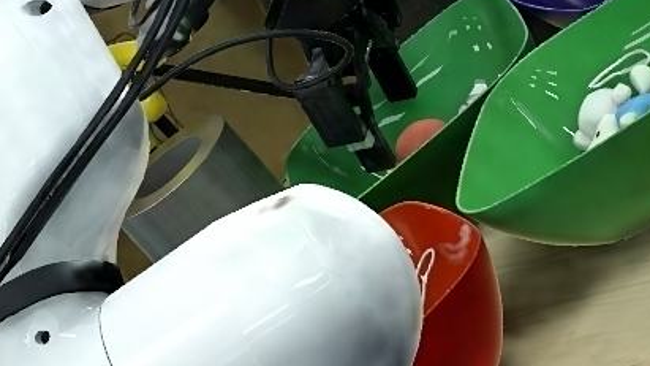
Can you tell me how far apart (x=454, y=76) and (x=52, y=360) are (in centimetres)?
87.4

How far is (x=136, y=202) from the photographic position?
7.496 ft

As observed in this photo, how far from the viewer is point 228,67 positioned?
8.559 feet

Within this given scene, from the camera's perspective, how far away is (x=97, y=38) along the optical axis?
5.302 ft

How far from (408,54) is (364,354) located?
0.884 m

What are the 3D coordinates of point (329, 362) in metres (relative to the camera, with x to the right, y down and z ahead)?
(0.002, 0.080, 1.526)

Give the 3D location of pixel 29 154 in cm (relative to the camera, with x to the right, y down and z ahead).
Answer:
(-13.6, -1.3, 156.6)

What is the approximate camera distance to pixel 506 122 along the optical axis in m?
2.194

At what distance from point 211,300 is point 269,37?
0.593 meters

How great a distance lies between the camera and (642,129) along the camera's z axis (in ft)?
6.576

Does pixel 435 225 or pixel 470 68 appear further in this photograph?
pixel 470 68

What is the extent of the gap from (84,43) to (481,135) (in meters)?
0.609

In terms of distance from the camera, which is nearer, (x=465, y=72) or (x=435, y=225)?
(x=435, y=225)

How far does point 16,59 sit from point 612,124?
61.5cm

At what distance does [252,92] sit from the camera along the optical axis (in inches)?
103.07

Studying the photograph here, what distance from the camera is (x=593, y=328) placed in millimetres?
2037

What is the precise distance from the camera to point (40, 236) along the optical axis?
1.572 m

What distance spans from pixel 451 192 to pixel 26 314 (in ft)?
2.333

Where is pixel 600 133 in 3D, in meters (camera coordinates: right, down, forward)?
(0.169, -0.030, 2.106)

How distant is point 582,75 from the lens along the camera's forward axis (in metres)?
2.202
